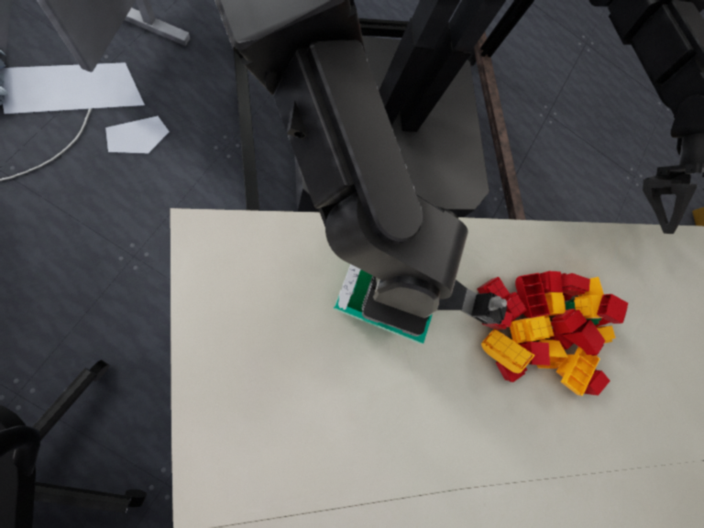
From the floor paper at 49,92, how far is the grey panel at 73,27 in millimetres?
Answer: 367 mm
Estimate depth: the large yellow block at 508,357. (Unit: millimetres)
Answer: 540 mm
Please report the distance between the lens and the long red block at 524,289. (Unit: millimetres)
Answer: 584 mm
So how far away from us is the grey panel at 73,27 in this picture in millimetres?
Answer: 1021 mm
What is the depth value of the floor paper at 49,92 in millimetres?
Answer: 1273 mm
